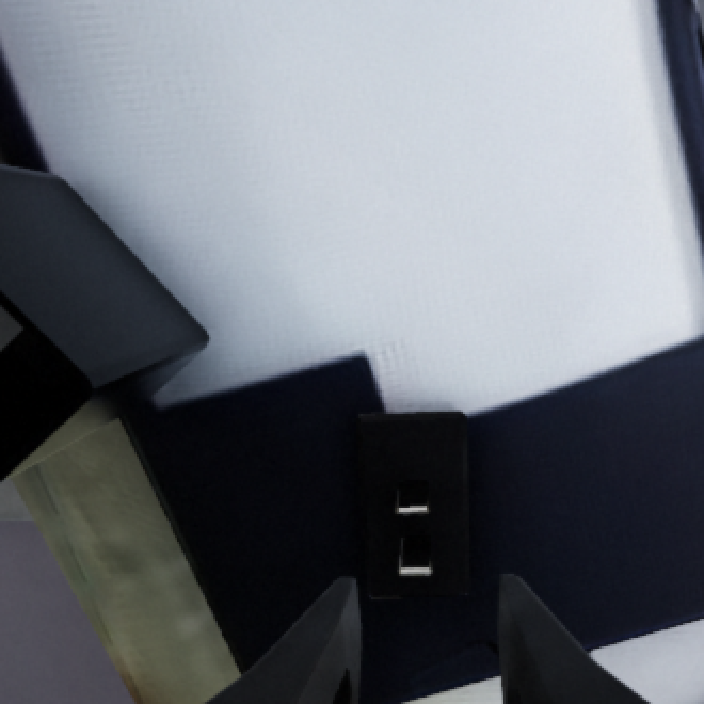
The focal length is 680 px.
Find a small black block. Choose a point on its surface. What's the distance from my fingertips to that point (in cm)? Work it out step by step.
Where the fingertips would meet: at (428, 605), depth: about 11.5 cm
Small black block: at (423, 453), depth: about 14.1 cm
Ahead = object depth - fingertip depth = 14.1 - 11.5 = 2.6 cm
Right of the fingertips: about -0.2 cm
Down from the fingertips: about -2.5 cm
Distance = sqrt(ahead^2 + right^2 + down^2) = sqrt(2.6^2 + (-0.2)^2 + (-2.5)^2) = 3.6 cm
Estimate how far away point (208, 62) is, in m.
0.126
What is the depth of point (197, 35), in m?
0.125
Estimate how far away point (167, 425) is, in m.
0.145
